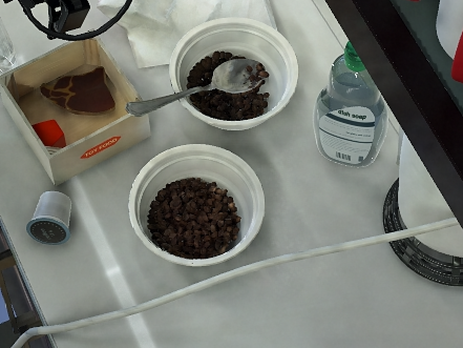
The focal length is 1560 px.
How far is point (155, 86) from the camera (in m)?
1.924
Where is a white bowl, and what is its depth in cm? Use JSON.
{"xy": [259, 46], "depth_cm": 192.5}
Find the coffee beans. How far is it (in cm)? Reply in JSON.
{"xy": [200, 187], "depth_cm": 183.3}
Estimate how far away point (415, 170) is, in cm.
167.5
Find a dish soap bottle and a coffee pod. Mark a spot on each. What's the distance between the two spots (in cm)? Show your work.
Dish soap bottle: pixel (348, 102), depth ≈ 174.5 cm
Coffee pod: pixel (51, 206), depth ≈ 178.7 cm
Gap in the image plane ≈ 35.7 cm
Depth gap = 178.7 − 174.5 = 4.2 cm
Total distance = √(gap in the image plane² + depth gap²) = √(35.7² + 4.2²) = 35.9 cm
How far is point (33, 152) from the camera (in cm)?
187.1
